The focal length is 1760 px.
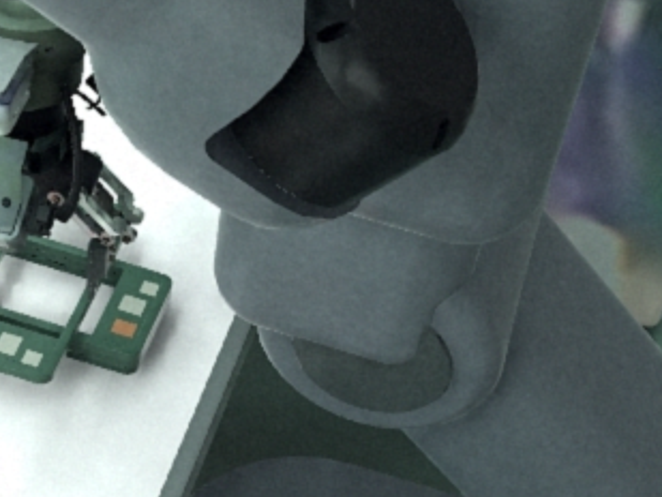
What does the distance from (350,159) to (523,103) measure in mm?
136

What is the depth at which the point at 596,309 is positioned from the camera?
1.159 metres

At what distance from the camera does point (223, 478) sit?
172.8 centimetres

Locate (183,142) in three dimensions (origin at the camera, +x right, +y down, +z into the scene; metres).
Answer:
(-0.061, -0.044, 0.728)

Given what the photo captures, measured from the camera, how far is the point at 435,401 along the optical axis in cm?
107.5

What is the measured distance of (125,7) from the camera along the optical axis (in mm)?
684

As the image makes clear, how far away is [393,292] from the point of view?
39.54 inches

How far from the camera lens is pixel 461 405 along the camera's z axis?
107.2 cm

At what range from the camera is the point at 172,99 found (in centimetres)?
71.0

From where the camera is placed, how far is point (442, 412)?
1081 mm

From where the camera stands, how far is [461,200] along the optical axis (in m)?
0.877

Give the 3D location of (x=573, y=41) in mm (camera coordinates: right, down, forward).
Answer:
(112, -96, 812)

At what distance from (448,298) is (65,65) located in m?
0.255

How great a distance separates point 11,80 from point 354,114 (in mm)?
288

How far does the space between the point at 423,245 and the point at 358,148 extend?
0.258m

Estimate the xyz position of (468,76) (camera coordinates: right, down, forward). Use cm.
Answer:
(5.8, -7.3, 74.7)
